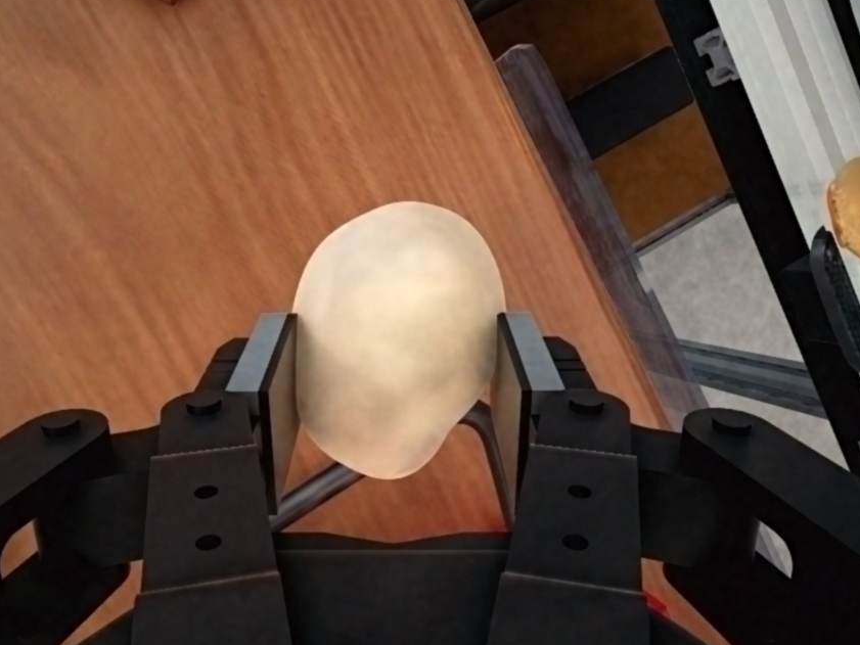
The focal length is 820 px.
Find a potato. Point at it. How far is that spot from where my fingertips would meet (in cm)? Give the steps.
Where the fingertips would meet: pixel (396, 371), depth: about 15.5 cm
Potato: pixel (383, 286), depth: about 14.8 cm
Forward = object depth - fingertip depth = 14.8 - 15.5 = -0.7 cm
Right of the fingertips: about -0.2 cm
Down from the fingertips: about -1.6 cm
Distance = sqrt(forward^2 + right^2 + down^2) = sqrt((-0.7)^2 + (-0.2)^2 + (-1.6)^2) = 1.8 cm
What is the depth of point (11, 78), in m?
0.236
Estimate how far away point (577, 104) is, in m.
0.753
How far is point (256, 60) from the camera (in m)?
0.251
